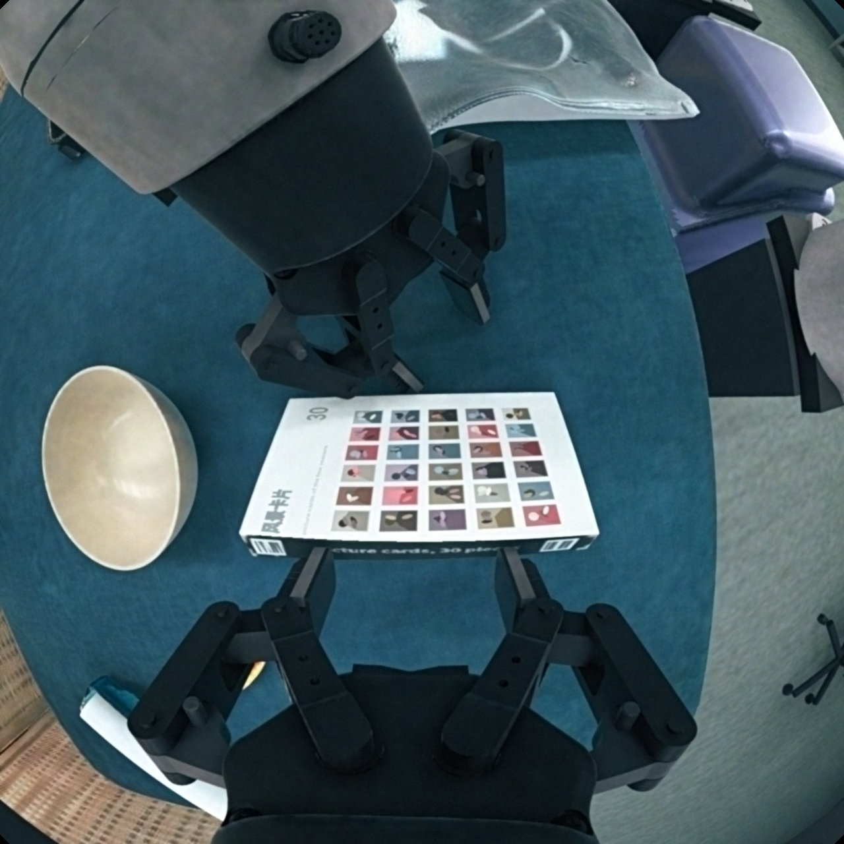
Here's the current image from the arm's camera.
How far is the beige bowl at pixel (107, 452) from the tool's pointing line, up or down, in the wrist camera image? In cm, please. up by 2.3
Depth estimate for the beige bowl at pixel (107, 452), please. In cm, please. 22.5
If I wanted my jaws lined up with the beige bowl at pixel (107, 452), how far would I slide sideways? In cm, please. left by 21.7
